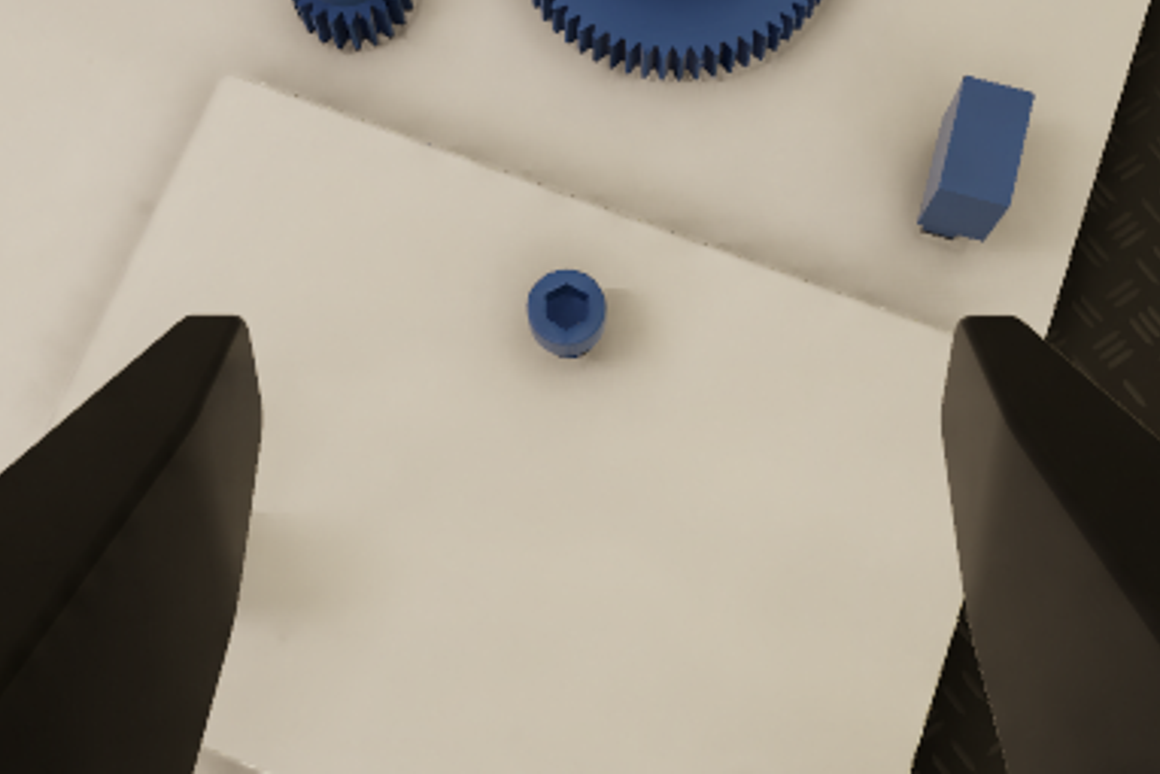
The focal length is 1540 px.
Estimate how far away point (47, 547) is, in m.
0.082
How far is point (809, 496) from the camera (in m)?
0.250
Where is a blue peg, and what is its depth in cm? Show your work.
Position in the image: (961, 165)
Endpoints: (958, 236), (994, 82)
Apparent size = √((994 - 958)² + (236 - 82)²) = 158 px
True size ≈ 2.7 cm
Depth = focal length × true size / apparent size = 1540 × 2.7 / 158 = 26.3 cm
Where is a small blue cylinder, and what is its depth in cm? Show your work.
Position in the image: (563, 302)
Endpoints: (566, 270), (566, 358)
Apparent size = 358 - 270 = 88 px
True size ≈ 1.4 cm
Depth = focal length × true size / apparent size = 1540 × 1.4 / 88 = 24.5 cm
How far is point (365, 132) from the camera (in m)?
0.268
